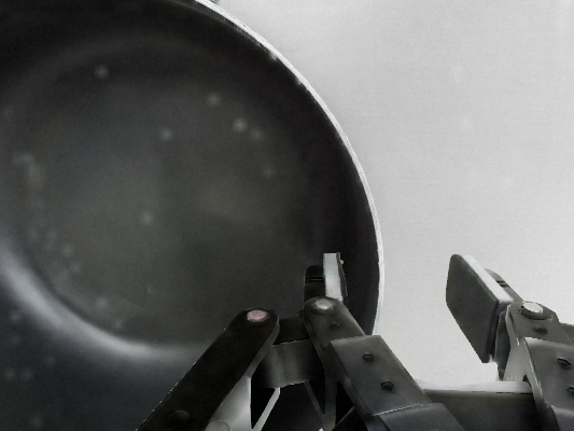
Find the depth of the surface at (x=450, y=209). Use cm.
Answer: Around 27.0 cm
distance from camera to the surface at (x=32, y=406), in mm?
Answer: Around 250 mm
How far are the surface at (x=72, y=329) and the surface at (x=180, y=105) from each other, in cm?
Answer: Around 16.9 cm
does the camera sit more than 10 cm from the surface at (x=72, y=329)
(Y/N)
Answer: Y
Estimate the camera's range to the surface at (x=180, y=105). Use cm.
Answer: Around 25.3 cm
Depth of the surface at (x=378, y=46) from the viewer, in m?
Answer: Around 0.243 m
